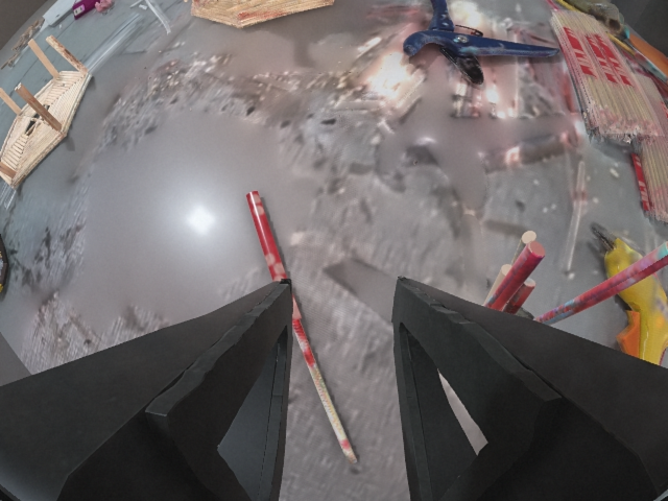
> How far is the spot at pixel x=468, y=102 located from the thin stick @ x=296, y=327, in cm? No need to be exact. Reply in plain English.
A straight line from the spot at pixel x=468, y=102 to the thin stick @ x=296, y=327 would be 21 centimeters long.
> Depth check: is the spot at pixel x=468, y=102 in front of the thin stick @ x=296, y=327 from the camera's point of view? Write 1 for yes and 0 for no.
0
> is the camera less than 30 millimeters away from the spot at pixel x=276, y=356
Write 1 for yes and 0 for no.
0
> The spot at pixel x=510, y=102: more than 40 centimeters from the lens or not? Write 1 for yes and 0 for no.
0
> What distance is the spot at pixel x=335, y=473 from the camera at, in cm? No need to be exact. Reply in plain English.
The z-distance from the camera to the spot at pixel x=335, y=473 is 14 centimeters.
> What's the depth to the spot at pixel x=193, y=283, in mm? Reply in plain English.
The range from the camera to the spot at pixel x=193, y=283 is 179 millimeters.
